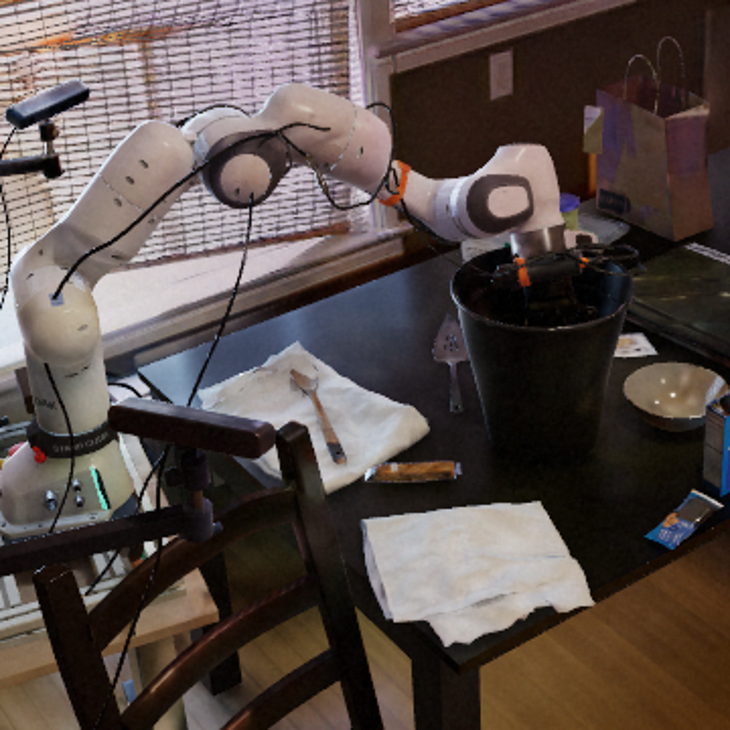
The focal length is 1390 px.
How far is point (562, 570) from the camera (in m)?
1.93
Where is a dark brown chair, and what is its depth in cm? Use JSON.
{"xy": [268, 512], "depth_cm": 178.2}
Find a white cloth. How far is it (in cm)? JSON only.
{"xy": [467, 601], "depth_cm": 186.7}
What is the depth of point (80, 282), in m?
1.93
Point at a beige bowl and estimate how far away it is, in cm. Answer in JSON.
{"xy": [684, 394], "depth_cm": 228.6}
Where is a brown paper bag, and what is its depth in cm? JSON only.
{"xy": [670, 175], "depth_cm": 271.0}
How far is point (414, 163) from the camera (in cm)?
341.6
